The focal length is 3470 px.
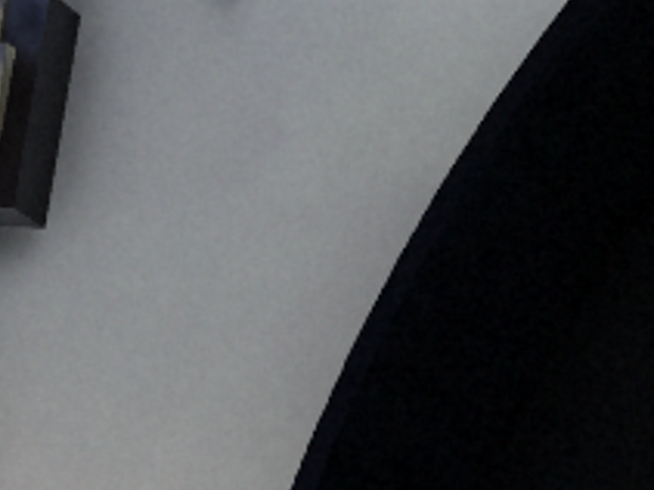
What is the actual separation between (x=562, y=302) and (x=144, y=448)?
0.052 metres

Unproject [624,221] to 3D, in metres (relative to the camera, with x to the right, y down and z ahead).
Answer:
(0.032, -0.003, 0.372)

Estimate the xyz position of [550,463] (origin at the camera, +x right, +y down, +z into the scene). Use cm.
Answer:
(2.4, 2.3, 37.1)

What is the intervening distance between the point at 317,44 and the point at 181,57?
0.66 inches

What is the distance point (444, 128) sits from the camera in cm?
38.7

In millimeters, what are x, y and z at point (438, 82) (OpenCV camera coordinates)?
(12, -18, 389)

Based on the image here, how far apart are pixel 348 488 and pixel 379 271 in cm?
5.0

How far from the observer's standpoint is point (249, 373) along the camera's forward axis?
0.387 m

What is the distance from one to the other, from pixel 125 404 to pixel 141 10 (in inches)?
1.85

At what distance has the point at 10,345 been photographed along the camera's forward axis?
0.398 m

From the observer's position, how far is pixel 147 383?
0.391 meters

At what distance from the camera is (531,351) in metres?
0.368

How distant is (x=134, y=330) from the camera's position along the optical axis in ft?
1.290

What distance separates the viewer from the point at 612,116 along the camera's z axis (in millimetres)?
354

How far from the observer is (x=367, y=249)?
0.386 meters

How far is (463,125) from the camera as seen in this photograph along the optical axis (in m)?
0.386

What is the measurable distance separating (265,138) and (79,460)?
4.2 centimetres
